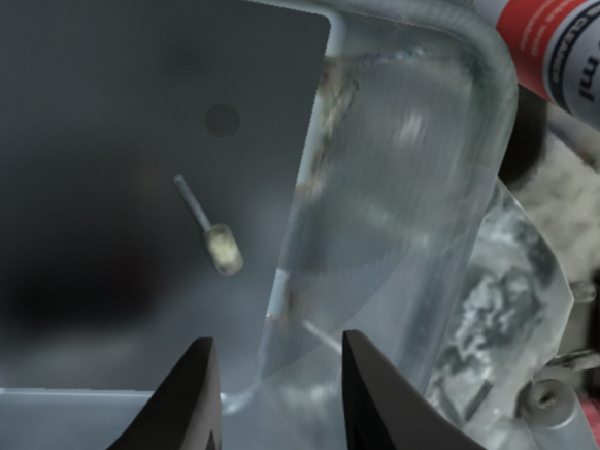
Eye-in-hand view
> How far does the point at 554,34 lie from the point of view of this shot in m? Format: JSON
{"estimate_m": 0.36}
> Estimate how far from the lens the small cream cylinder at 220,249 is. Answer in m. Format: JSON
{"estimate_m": 0.19}
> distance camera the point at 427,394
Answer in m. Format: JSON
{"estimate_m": 0.31}
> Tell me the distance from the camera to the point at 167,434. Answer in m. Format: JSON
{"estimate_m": 0.08}
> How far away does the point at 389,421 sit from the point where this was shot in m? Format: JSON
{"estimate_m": 0.08}
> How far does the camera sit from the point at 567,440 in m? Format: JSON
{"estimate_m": 0.34}
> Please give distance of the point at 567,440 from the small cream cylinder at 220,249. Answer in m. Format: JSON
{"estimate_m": 0.23}
